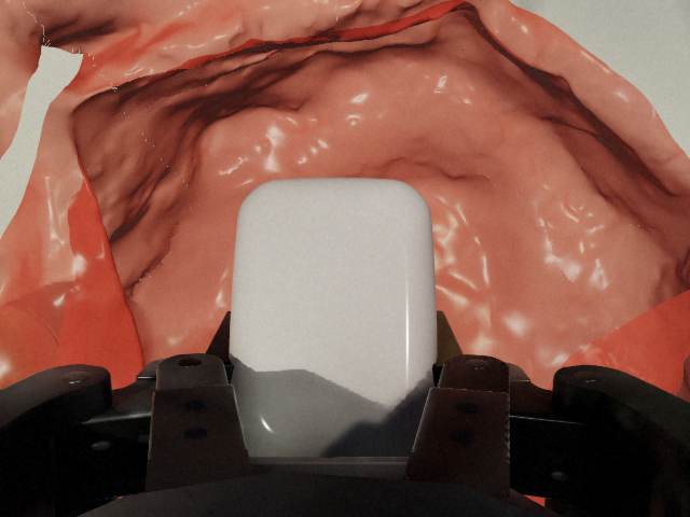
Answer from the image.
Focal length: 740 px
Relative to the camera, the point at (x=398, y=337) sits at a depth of 14 centimeters.
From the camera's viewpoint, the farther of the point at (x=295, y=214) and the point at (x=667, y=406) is the point at (x=295, y=214).
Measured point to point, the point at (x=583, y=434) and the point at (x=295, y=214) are 7 centimeters apart.
